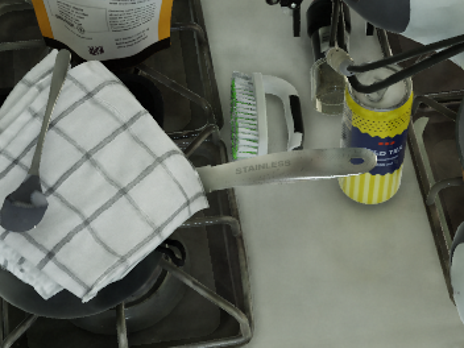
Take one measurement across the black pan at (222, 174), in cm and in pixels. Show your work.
True size: about 2.7 cm
Opposite edges: (286, 151), (290, 183)
Apparent size = sqrt((290 - 286)^2 + (183 - 151)^2) = 32 px
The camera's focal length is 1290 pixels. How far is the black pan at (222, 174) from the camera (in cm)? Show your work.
Depth = focal length * true size / apparent size = 1290 * 2.7 / 32 = 108.8 cm
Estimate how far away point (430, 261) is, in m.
1.127
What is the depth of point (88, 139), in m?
0.989
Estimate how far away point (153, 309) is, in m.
1.126
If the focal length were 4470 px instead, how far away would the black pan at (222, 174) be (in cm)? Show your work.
Depth = focal length * true size / apparent size = 4470 * 2.7 / 32 = 377.2 cm
